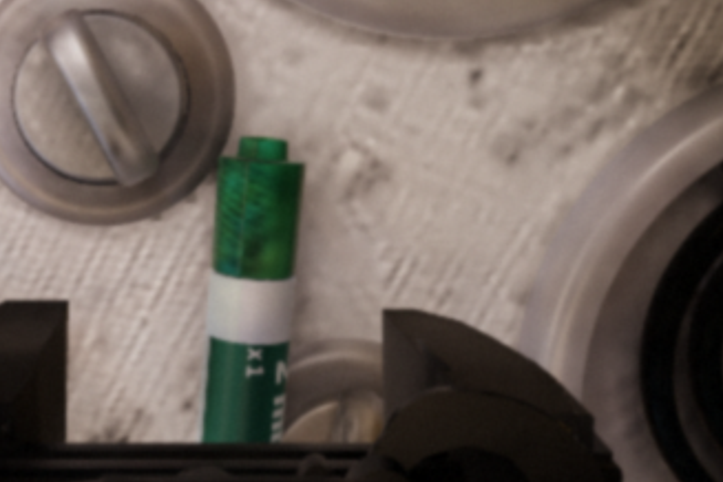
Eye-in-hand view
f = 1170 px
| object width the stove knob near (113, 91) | 33 millimeters |
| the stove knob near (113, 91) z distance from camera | 221 millimeters |
